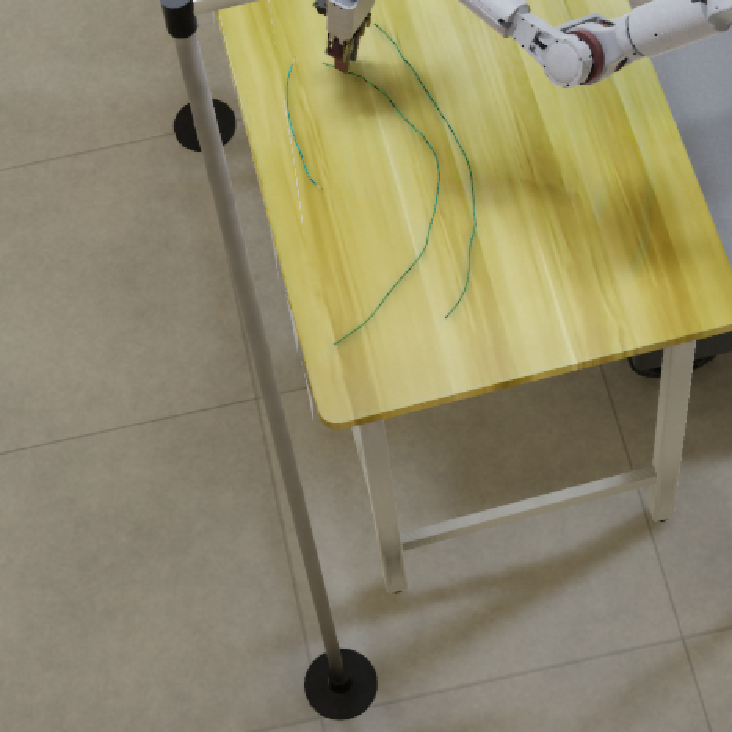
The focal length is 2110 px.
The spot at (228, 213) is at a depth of 2.19 m.
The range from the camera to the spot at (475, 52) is 3.12 m.
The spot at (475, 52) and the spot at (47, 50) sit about 1.28 m from each other.
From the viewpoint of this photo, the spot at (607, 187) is 2.99 m away.
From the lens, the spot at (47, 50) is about 4.12 m away.
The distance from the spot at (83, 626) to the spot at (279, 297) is 0.70 m.
